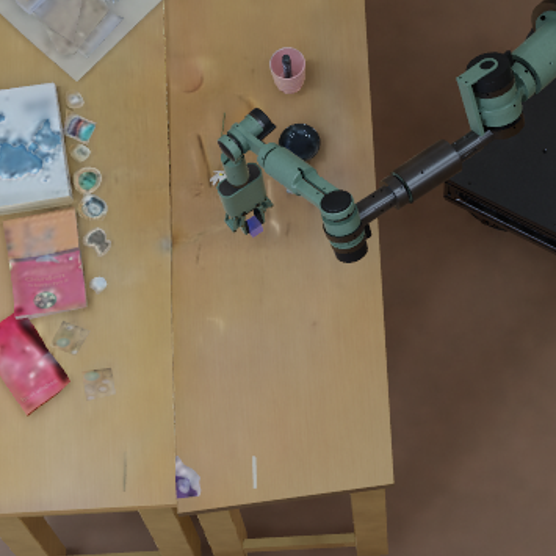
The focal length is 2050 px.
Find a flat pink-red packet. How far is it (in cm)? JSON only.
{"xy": [11, 342], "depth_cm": 437.7}
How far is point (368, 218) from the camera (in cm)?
387.7
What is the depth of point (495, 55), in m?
3.897
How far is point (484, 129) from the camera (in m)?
3.950
